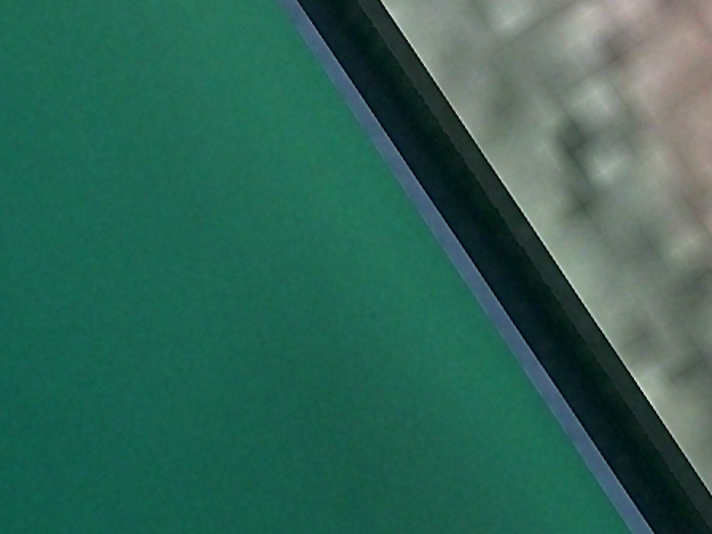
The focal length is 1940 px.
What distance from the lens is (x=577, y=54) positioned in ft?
0.53

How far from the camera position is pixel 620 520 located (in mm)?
169

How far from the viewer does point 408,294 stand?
0.17 m

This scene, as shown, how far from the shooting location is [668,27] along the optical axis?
0.16 metres

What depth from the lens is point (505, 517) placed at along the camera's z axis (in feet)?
0.55

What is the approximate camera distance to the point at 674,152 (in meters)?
0.16

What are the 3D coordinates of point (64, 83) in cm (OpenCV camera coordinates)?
(-2.5, -1.6, 16.6)

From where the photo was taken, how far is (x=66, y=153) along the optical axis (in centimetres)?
16.6

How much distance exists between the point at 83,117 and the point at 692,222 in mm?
52

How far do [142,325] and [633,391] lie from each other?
0.140ft

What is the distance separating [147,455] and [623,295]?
43 millimetres

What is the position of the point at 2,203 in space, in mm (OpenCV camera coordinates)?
(-30, -5, 166)

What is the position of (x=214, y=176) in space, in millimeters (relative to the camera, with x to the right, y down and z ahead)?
(-12, -8, 167)

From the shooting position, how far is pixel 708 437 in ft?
0.53

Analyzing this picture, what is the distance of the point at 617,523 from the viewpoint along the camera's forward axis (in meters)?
0.17

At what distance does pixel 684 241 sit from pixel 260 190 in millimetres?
36
